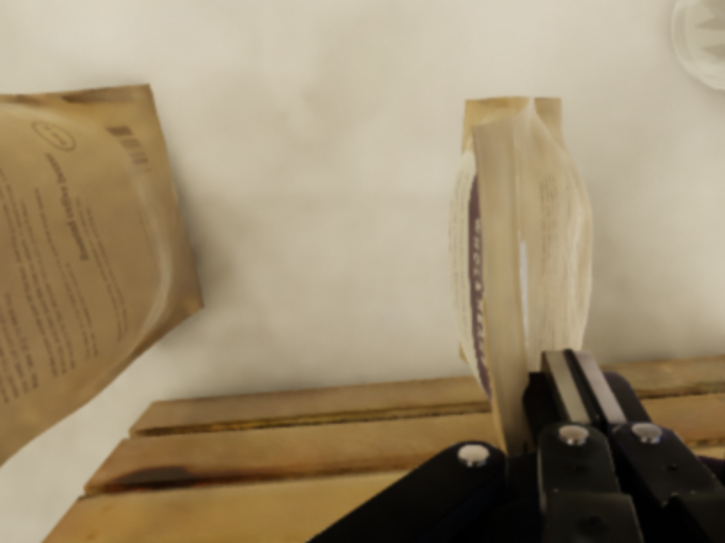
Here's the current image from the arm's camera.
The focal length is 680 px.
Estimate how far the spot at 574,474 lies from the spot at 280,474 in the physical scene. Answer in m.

Best guess: 0.235 m.

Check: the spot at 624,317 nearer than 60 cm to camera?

yes

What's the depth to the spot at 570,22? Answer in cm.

It's roughly 34.2 cm from the lens.

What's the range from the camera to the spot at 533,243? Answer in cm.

Roughly 15.8 cm from the viewpoint.

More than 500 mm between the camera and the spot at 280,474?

no

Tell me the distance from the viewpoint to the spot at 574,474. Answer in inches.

Roughly 4.2 in from the viewpoint.

